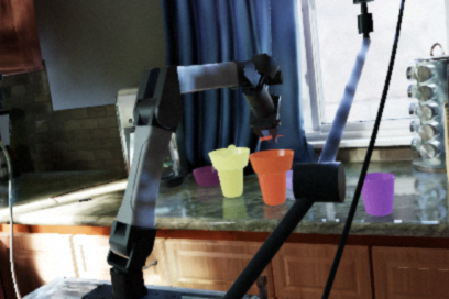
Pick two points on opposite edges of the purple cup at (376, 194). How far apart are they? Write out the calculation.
True span ~ 6.7 cm
Opposite edges: (362, 194), (393, 194)
Span in pixels = 393 - 362 = 31 px
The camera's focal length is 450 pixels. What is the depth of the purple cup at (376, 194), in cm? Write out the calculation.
Depth = focal length * true span / span in pixels = 450 * 6.7 / 31 = 97.3 cm
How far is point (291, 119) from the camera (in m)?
1.51
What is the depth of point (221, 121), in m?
1.70
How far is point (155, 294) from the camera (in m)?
0.88
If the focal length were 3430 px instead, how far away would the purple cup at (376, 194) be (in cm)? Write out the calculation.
Depth = focal length * true span / span in pixels = 3430 * 6.7 / 31 = 741.3 cm
